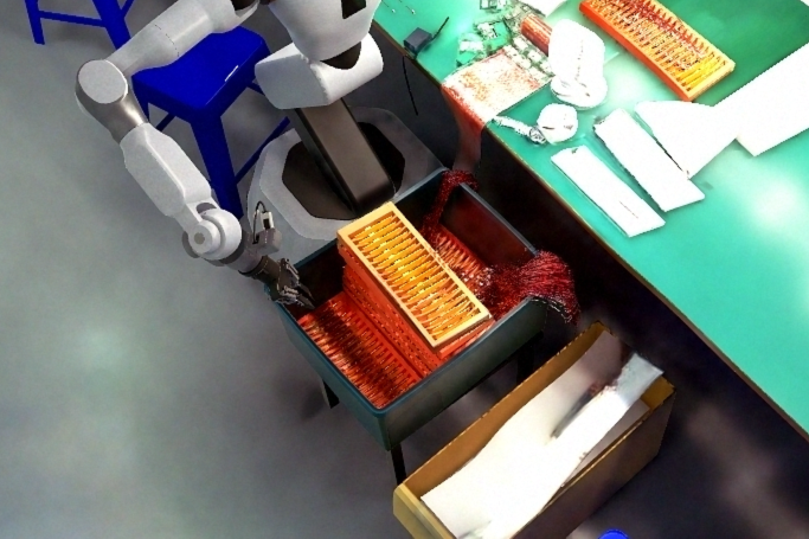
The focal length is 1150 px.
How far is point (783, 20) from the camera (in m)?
2.740
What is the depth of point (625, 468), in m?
2.794
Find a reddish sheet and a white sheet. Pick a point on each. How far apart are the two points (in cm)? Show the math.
Reddish sheet: at (476, 79), depth ≈ 267.8 cm
White sheet: at (540, 442), depth ≈ 269.2 cm
Offset across the image ≈ 86.3 cm
Depth offset = 269.2 − 267.8 = 1.4 cm
Straight-line distance = √(offset across the image² + depth offset²) = √(86.3² + 1.4²) = 86.3 cm
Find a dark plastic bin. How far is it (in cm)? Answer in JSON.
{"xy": [517, 331], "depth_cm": 263.5}
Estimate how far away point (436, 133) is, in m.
3.587
